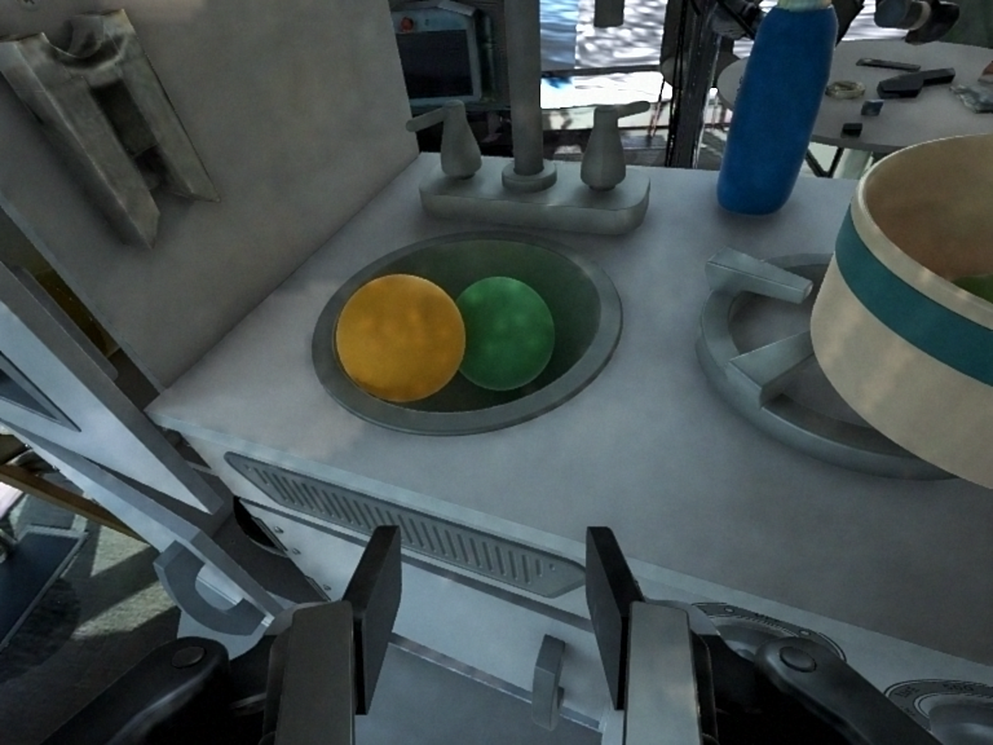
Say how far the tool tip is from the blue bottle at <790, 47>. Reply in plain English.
Estimated at 285 millimetres.
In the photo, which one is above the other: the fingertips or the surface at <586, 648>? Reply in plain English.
The fingertips appear above the surface at <586, 648> in the photo.
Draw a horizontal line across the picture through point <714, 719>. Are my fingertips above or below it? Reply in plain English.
In the picture, the fingertips are above point <714, 719>.
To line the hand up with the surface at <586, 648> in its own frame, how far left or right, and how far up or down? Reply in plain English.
The gripper should go 48 millimetres right and 119 millimetres down.
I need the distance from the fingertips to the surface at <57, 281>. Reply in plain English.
That's about 412 millimetres.
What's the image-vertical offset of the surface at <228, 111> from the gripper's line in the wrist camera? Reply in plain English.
Moving 152 millimetres up aligns it.
